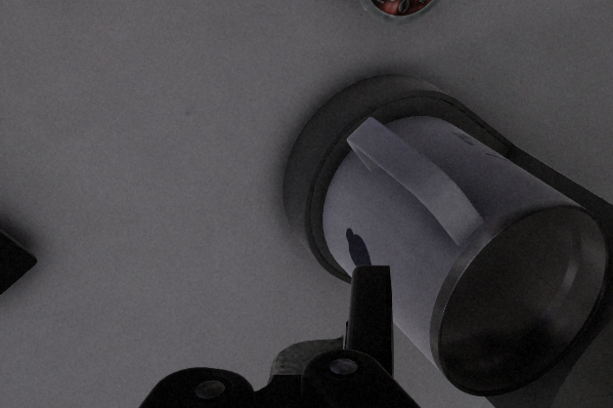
Input: How deep is the white mug seen at <502, 261> relative to the fingertips, in the gripper's pointing direction? No need to be exact.
Output: 21 cm.
Input: to point at the surface at <202, 21> how must the gripper move in left right and up down
No need to be exact.
Output: Left by 11 cm, up by 4 cm.
Input: Advance the TCP 9.1 cm along its approach direction: would it remain short of the surface at <466, 376>?
Output: Yes.
Input: How much approach distance remains between the fingertips and the surface at <202, 21>? No need to be exact.
Output: 19 cm.
